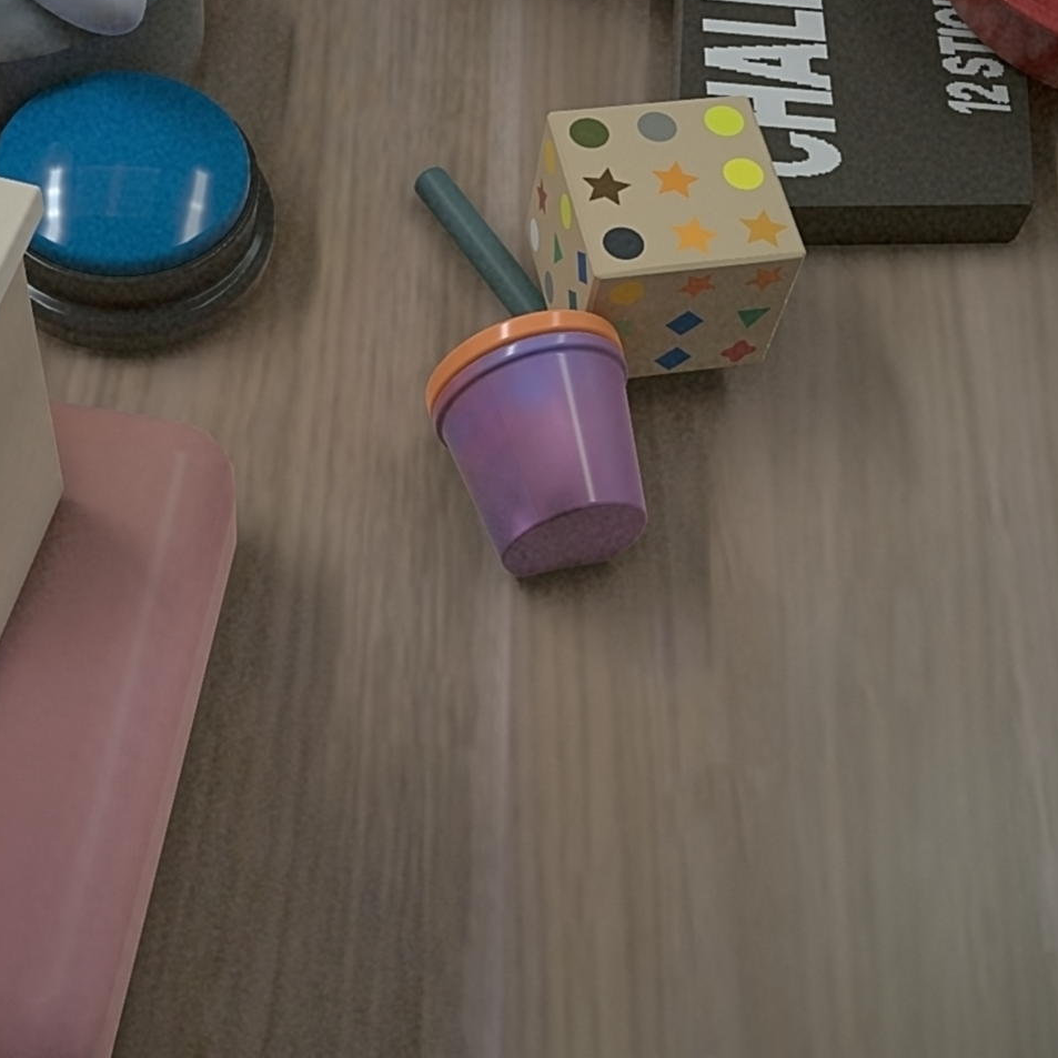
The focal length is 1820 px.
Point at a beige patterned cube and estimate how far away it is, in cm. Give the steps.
Pixel: (667, 230)
Edge pixels: (650, 103), (680, 371)
Span in pixels = sqrt((680 - 650)^2 + (371 - 103)^2) = 270 px
Physical span ≈ 7.9 cm
Distance from the camera = focal length * physical span / span in pixels = 1820 * 7.9 / 270 = 53.3 cm
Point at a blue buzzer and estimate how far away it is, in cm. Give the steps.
Pixel: (118, 213)
Edge pixels: (92, 73), (180, 342)
Span in pixels = sqrt((180 - 92)^2 + (342 - 73)^2) = 283 px
Physical span ≈ 8.8 cm
Distance from the camera = focal length * physical span / span in pixels = 1820 * 8.8 / 283 = 56.6 cm
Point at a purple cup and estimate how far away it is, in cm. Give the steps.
Pixel: (520, 444)
Edge pixels: (456, 465), (630, 421)
Span in pixels = sqrt((630 - 456)^2 + (465 - 421)^2) = 179 px
Physical span ≈ 5.1 cm
Distance from the camera = focal length * physical span / span in pixels = 1820 * 5.1 / 179 = 51.9 cm
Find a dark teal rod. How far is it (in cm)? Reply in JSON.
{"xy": [455, 220], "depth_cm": 58.0}
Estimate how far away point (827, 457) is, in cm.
55.8
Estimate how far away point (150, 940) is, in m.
0.464
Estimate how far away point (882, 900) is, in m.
0.486
